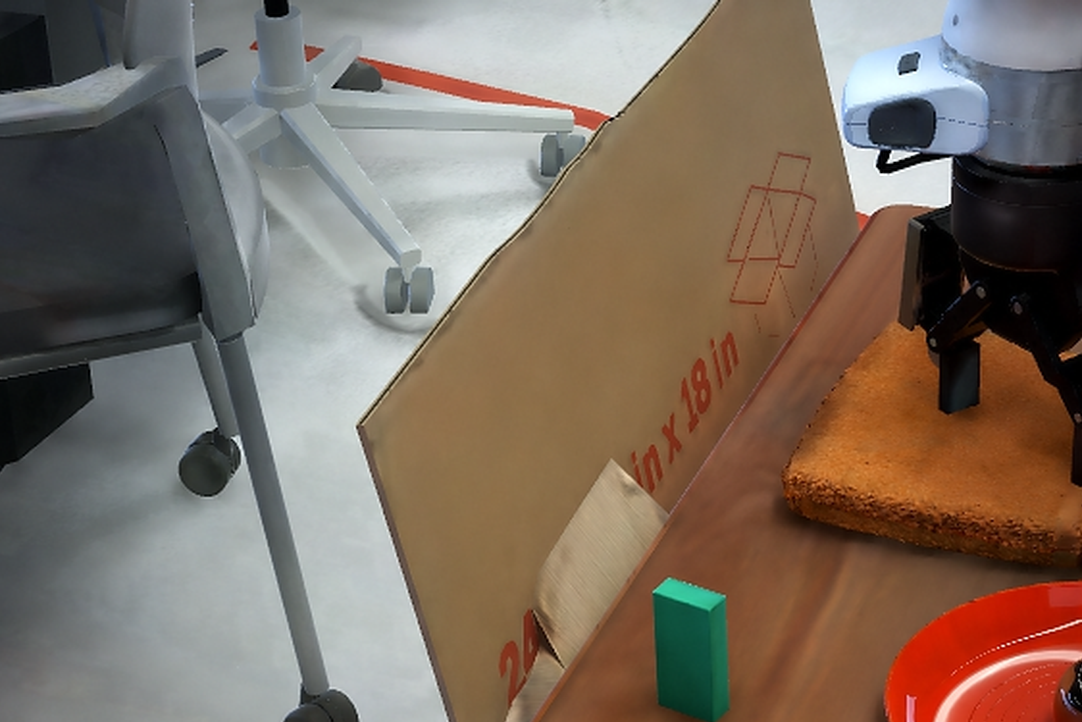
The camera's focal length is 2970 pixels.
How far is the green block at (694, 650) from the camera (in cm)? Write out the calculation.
Actual span: about 3.2 cm
Endpoints: (654, 652), (727, 649)
Span in the image = sqrt((727 - 654)^2 + (652 - 649)^2) = 73 px
Distance from the camera = focal length * actual span / span in the image = 2970 * 3.2 / 73 = 130.2 cm
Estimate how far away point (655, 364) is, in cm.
148.6
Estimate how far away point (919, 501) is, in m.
1.382
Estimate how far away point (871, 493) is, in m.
1.390
